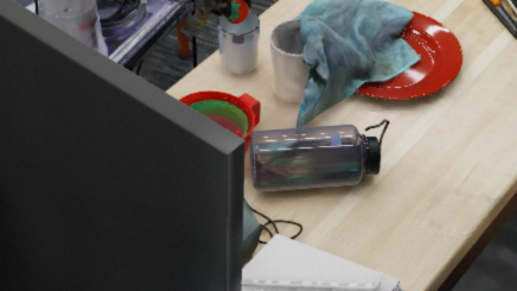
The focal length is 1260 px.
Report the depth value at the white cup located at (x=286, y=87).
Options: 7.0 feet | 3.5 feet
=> 7.0 feet
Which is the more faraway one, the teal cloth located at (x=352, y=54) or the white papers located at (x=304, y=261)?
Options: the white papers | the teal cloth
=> the teal cloth
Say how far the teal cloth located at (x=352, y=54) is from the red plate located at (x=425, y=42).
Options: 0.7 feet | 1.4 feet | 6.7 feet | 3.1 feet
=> 0.7 feet
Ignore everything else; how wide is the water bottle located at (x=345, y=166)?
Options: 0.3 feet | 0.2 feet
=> 0.3 feet
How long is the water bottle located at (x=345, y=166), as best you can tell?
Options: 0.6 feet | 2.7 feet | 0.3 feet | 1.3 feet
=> 0.6 feet
